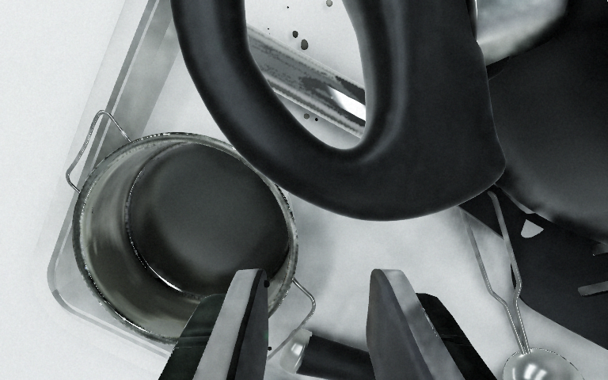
* **Euclidean distance to the small steel pot seen at x=172, y=237 from fingertips:** 12.3 cm
* **finger-to-surface at x=334, y=127 gap:** 10.4 cm
* **the surface at x=496, y=108 depth along approach from fingertips:** 3.4 cm
* **the surface at x=509, y=253 L/R of the fingertips:** right
* **fingers-to-surface at x=496, y=108 vertical offset, gripper frame:** 4.5 cm up
* **the surface at x=496, y=108 side relative to gripper (left/right):** right
* **the surface at x=509, y=253 offset from the fingertips along pointing direction:** 8.2 cm
